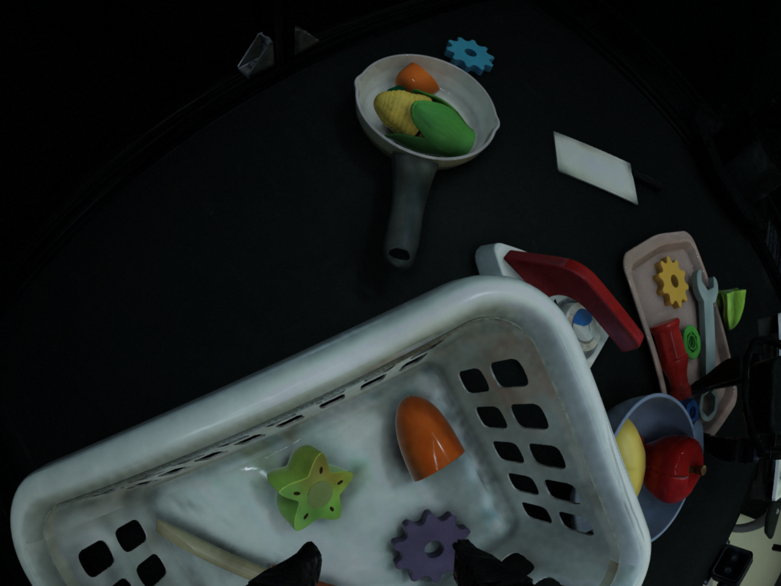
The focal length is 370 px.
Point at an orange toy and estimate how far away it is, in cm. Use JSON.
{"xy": [415, 437], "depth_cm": 19.5}
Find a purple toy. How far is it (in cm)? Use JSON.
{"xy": [417, 569], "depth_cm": 19.1}
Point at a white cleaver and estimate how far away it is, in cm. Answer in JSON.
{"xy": [620, 176], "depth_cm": 32.4}
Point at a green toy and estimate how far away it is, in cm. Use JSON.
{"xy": [320, 496], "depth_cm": 17.7}
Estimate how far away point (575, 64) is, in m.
0.37
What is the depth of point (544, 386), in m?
0.15
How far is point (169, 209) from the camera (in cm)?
23.6
